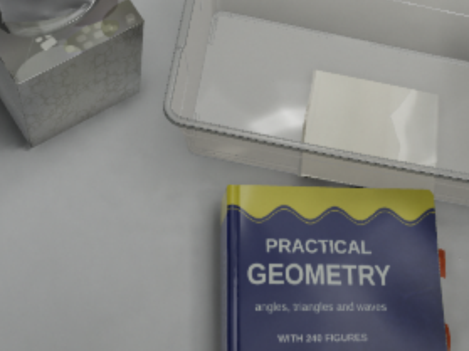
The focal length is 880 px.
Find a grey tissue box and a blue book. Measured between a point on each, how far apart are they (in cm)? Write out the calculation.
Grey tissue box: at (93, 66), depth: about 71.0 cm
Blue book: at (363, 350), depth: about 71.7 cm
Gap in the image plane: about 31.8 cm
Depth gap = 71.7 - 71.0 = 0.7 cm
Total distance = sqrt(gap in the image plane^2 + depth gap^2) = sqrt(31.8^2 + 0.7^2) = 31.8 cm
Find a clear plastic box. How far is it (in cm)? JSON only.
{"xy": [252, 36], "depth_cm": 85.4}
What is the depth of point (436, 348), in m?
0.727
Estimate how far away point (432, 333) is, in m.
0.732
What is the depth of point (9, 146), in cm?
77.5
